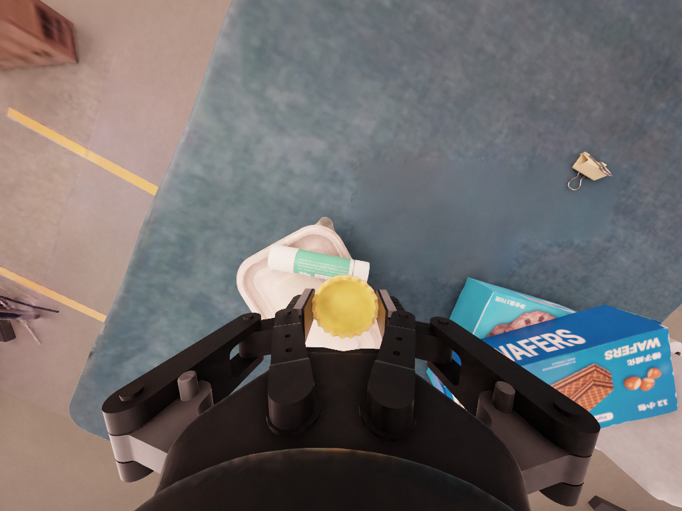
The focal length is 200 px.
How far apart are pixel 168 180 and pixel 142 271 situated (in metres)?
0.137

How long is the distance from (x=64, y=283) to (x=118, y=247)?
393 millimetres

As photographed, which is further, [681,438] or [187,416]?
[681,438]

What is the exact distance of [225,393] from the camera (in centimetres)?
8.6

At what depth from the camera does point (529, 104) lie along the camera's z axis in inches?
9.39

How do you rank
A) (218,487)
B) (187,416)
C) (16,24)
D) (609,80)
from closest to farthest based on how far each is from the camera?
(218,487) < (187,416) < (609,80) < (16,24)

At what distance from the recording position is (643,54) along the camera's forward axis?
0.741 ft

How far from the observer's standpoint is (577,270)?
274mm

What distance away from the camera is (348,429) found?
0.051m

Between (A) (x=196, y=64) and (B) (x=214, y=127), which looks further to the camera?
(A) (x=196, y=64)

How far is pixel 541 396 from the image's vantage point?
0.197 ft

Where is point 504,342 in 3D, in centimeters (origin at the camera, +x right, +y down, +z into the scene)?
(18.1, 9.6, 22.6)

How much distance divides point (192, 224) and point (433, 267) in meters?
0.334

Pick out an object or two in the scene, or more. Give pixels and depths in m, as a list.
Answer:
- binder clip (586, 167): 0.240 m
- light blue cookie box (491, 305): 0.233 m
- yellow fluted cup (342, 305): 0.149 m

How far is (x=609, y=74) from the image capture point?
0.756 ft

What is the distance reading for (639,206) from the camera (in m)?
0.256

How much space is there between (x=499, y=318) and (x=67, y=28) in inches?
69.53

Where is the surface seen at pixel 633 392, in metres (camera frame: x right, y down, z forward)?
(0.279, 0.131, 0.195)
